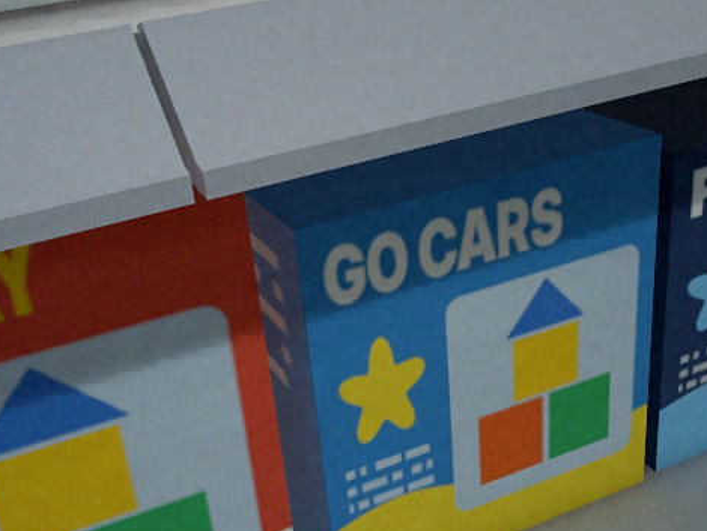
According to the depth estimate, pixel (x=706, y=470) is 58.6 cm from the camera.
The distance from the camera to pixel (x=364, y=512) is 49.1 cm.
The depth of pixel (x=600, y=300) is 51.3 cm.
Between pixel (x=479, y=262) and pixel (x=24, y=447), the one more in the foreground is pixel (x=24, y=447).
